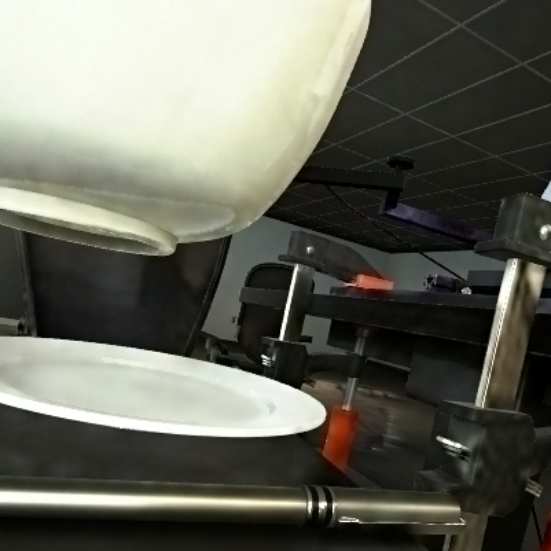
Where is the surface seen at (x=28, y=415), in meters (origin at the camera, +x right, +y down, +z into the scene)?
(-0.095, 0.055, 0.174)

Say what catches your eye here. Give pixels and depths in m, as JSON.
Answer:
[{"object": "white plate", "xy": [125, 381], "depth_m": 0.256}, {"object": "pen", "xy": [263, 509], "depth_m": 0.113}]

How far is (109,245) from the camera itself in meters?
0.150

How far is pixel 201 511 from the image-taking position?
0.352 feet

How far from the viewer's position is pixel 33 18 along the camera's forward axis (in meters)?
0.079

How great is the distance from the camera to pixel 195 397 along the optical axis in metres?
0.248

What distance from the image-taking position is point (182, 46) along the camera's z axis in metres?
0.086

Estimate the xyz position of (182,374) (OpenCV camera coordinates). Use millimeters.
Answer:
(-62, 69, 307)

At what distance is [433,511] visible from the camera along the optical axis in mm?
130

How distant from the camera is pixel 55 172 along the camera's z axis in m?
0.094

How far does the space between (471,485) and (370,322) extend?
143mm

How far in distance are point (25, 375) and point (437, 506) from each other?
0.637 ft

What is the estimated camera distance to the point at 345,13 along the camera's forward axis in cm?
10.9

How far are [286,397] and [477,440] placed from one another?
4.36 inches
